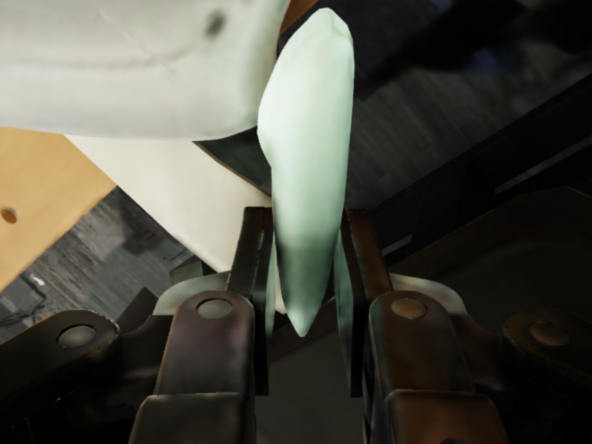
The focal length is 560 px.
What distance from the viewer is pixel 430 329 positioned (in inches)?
3.13

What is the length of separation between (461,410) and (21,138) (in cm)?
23.0

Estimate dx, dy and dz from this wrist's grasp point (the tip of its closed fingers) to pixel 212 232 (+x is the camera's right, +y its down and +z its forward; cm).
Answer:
(-2.5, -0.3, 2.2)

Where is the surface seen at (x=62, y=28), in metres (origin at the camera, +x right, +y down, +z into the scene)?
(-0.035, -0.029, 0.084)

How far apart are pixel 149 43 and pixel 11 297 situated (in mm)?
1800

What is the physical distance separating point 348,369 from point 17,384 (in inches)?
2.15

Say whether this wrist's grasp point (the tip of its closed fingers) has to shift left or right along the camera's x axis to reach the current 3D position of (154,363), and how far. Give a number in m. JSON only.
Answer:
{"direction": "left", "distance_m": 0.023}

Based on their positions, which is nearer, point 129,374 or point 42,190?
point 129,374

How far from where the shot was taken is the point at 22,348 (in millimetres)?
75

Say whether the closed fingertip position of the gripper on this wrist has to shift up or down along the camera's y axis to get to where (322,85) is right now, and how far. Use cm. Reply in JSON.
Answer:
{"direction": "up", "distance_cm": 2.7}

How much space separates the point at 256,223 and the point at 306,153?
0.03 metres

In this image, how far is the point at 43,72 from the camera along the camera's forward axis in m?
0.09

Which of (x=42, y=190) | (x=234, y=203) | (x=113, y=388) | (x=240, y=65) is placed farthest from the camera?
(x=42, y=190)

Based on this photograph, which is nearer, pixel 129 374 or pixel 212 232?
pixel 129 374

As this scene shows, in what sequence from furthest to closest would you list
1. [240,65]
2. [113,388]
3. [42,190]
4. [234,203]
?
[42,190] > [234,203] > [240,65] > [113,388]

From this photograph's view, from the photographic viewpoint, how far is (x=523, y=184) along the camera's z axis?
2.701ft

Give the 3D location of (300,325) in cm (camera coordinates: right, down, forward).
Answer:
(0.1, 2.3, 12.8)

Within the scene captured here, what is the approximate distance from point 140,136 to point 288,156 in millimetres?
34

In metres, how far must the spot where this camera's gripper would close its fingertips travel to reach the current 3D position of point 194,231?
0.04

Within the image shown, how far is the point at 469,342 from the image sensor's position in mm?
86

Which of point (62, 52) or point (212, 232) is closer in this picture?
point (62, 52)

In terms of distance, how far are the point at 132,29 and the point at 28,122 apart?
0.101 feet

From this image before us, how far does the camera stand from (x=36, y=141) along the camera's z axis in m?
0.24

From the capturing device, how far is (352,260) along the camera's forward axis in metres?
0.10

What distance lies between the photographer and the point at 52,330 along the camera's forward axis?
0.260 ft

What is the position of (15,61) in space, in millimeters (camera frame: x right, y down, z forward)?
(-44, -25, 88)

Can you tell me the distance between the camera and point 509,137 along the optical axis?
0.81 metres
